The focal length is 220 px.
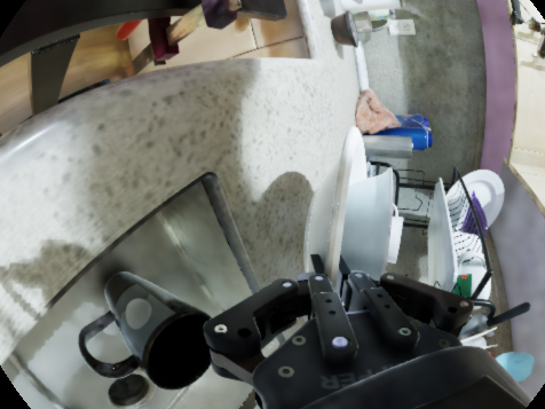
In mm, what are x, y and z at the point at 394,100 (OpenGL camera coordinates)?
(538, 462, -807)

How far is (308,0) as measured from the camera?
0.305 m

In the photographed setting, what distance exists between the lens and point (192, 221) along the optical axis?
0.864 feet

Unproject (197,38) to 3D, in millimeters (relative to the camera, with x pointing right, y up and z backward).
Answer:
(-218, 472, -486)

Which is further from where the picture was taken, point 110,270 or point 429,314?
point 110,270

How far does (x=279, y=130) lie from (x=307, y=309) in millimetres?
215

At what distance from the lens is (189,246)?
1.043 ft

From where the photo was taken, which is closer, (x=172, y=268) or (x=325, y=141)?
(x=172, y=268)

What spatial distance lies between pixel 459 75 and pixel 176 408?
140.2 centimetres

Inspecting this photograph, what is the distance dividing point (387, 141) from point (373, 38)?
20.23 inches

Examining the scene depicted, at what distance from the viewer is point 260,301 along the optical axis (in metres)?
0.097

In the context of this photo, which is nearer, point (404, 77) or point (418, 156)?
point (404, 77)

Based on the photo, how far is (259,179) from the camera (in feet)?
0.791

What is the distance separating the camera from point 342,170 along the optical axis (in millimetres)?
139

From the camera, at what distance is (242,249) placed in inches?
9.22

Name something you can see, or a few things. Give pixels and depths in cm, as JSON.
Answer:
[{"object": "white plate", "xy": [341, 173], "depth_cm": 13.8}, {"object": "black dish rack", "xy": [475, 300], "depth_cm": 25.6}, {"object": "black mug", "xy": [178, 337], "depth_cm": 21.2}]

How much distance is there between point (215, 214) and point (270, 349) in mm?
339

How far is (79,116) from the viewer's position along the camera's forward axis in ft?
0.277
